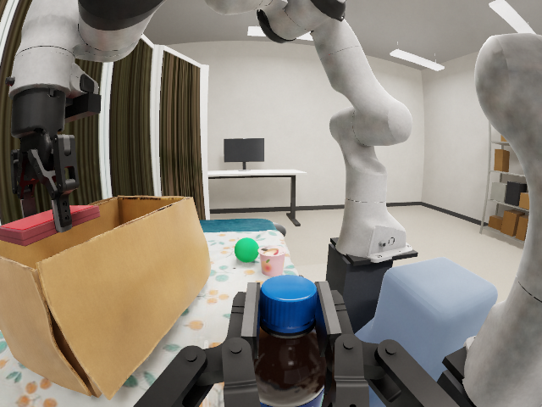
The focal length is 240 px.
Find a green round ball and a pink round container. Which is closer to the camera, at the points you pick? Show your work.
Green round ball: at (244, 245), depth ≈ 53.9 cm
Pink round container: at (276, 255), depth ≈ 48.0 cm
Depths: 48.0 < 53.9
Closer: pink round container
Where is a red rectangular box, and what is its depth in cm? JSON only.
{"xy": [27, 225], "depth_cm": 15.9}
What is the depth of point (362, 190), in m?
0.544
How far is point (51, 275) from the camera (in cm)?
13.4
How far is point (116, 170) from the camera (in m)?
0.993
